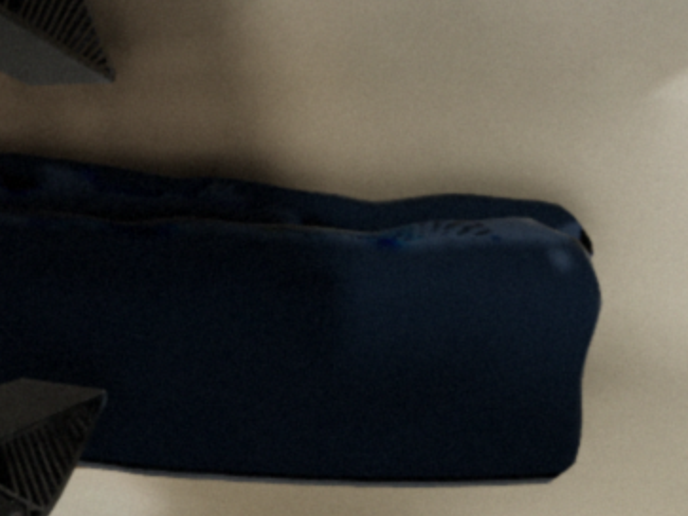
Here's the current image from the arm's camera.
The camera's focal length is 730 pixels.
how far away is the point at (29, 205) from the camera in this shot -> 0.211 m
Which is closer to where the photo was taken from, the point at (156, 465) or the point at (668, 46)? -> The point at (668, 46)
Determine whether the point at (162, 480) is positioned at a distance of less than 0.5 m from the camera. -> Yes
The point at (218, 38) is how far from the camera? -> 0.192 m
